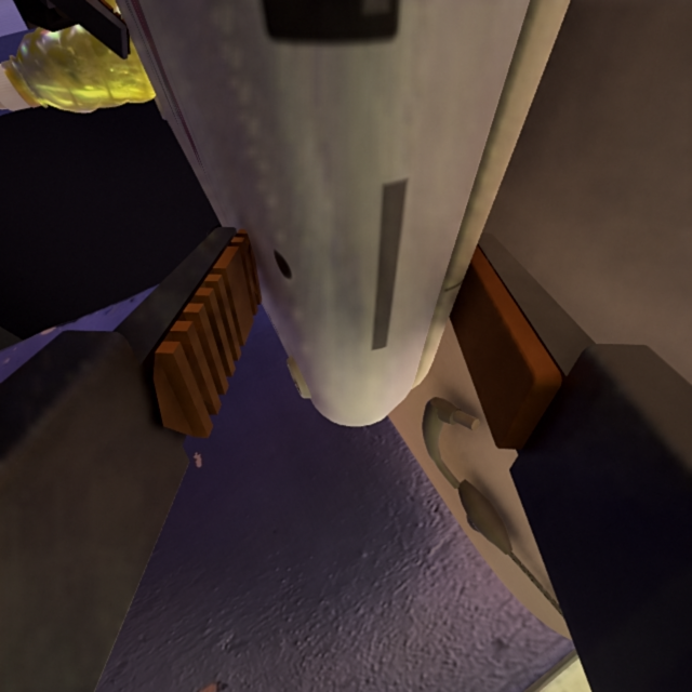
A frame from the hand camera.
Would you say the point at (349, 34) lies more than 0.94 centimetres from where the camera is? Answer yes or no.
yes
Based on this photo, what's the distance between the point at (337, 103) and the point at (349, 34), in cm? Just the number.
0.4
What depth would a depth sensor at the camera report for the point at (357, 65), in cm? Just the number.
2.4
Checking: how far is the point at (533, 309) from my camera right now, in cm? Just the number.
4.6
Does the camera see the point at (56, 69) at a greater distance than the point at (91, 579)? Answer yes or no.
yes
Quick one: depth of the point at (337, 103), in cm? Just the number.
2.6
